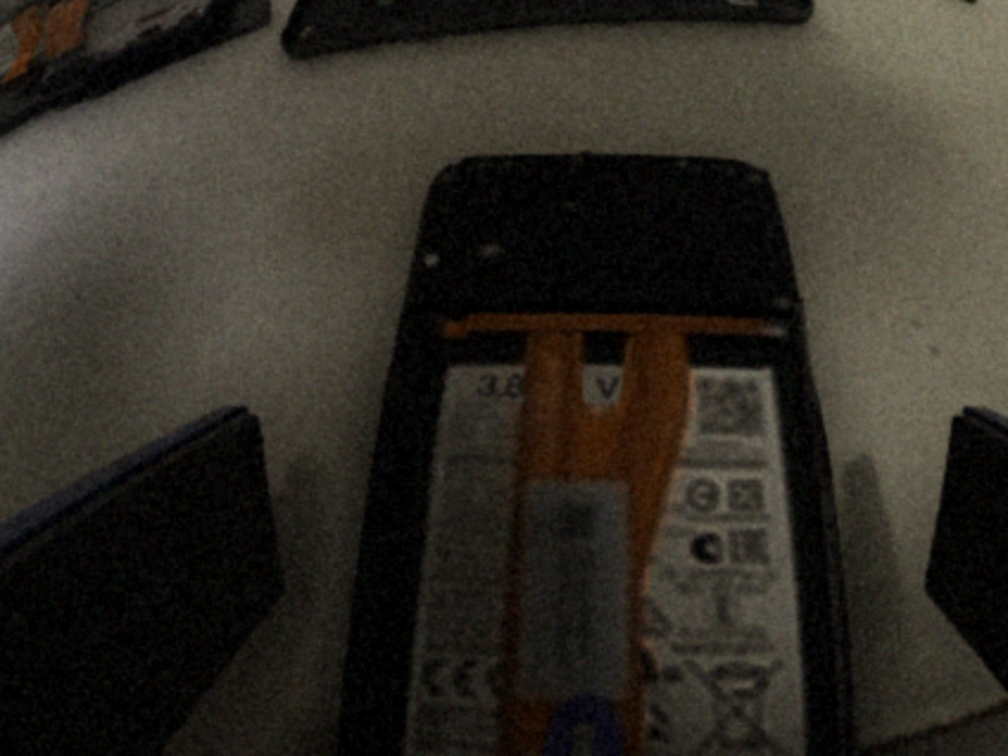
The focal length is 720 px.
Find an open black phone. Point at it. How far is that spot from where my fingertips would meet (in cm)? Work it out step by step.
Where the fingertips would meet: at (606, 507), depth ≈ 8.7 cm
Open black phone: at (526, 738), depth ≈ 9.0 cm
Forward = object depth − fingertip depth = 9.0 − 8.7 = 0.3 cm
Right of the fingertips ≈ -1.1 cm
Down from the fingertips ≈ 3.1 cm
Total distance = √(forward² + right² + down²) = √(0.3² + (-1.1)² + 3.1²) = 3.3 cm
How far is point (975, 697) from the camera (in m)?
0.100
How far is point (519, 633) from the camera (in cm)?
9.7
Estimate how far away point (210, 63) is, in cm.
18.2
